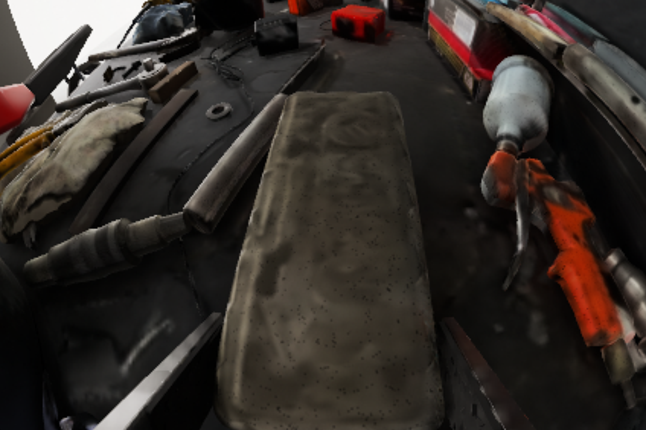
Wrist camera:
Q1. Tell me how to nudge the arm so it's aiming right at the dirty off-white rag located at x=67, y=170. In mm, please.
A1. Left by 242 millimetres; up by 67 millimetres.

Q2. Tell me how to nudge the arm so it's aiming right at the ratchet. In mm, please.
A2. Left by 220 millimetres; up by 168 millimetres.

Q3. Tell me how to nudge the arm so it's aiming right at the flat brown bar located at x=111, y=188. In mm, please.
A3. Left by 187 millimetres; up by 50 millimetres.

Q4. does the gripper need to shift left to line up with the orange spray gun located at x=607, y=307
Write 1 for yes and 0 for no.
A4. 0

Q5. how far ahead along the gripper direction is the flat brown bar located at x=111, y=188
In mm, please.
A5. 93 millimetres.

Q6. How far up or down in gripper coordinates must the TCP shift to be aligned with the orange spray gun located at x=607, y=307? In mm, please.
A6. Down by 11 millimetres.

